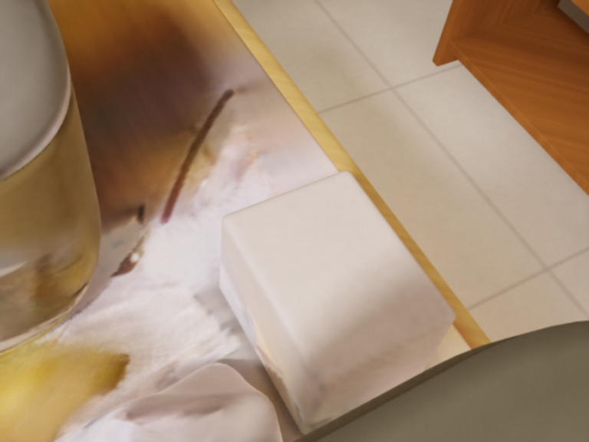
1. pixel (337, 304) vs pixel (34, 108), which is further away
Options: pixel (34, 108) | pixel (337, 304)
pixel (337, 304)
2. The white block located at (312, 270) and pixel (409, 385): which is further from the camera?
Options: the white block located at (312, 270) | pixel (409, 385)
the white block located at (312, 270)
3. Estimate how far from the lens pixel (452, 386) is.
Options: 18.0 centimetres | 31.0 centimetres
18.0 centimetres
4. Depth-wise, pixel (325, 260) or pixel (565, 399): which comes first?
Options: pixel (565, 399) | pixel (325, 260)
pixel (565, 399)
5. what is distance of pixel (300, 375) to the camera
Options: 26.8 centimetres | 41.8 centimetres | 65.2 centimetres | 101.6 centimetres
41.8 centimetres
